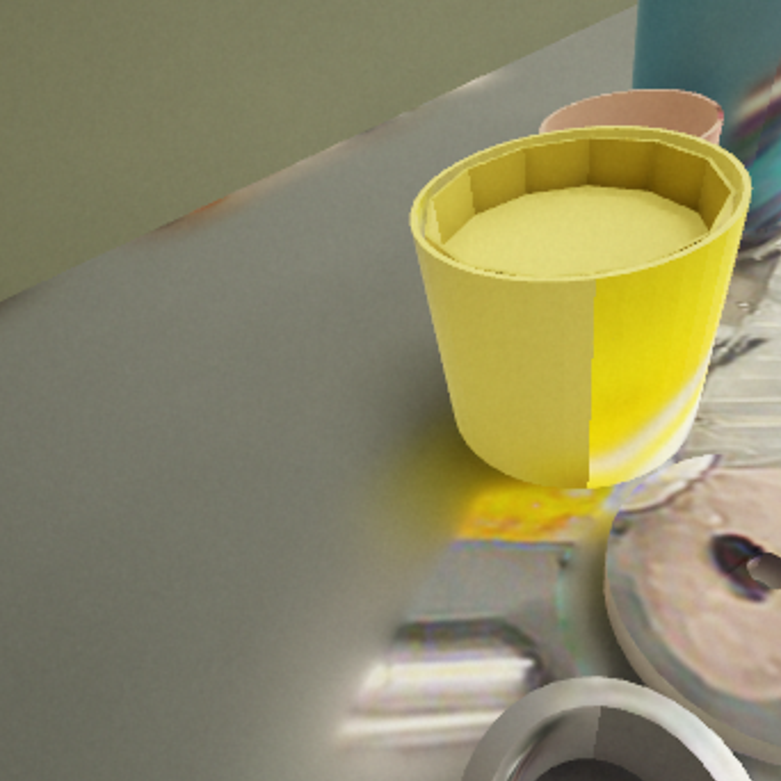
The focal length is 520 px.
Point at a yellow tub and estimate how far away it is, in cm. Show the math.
Location: (544, 428)
Opposite edges: (450, 390), (705, 379)
Apparent size = √((705 − 450)² + (390 − 379)²) = 255 px
True size ≈ 9.0 cm
Distance from the camera = focal length × true size / apparent size = 520 × 9.0 / 255 = 18.4 cm
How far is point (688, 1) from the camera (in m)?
0.234
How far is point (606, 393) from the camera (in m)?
0.161
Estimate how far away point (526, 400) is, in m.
0.169
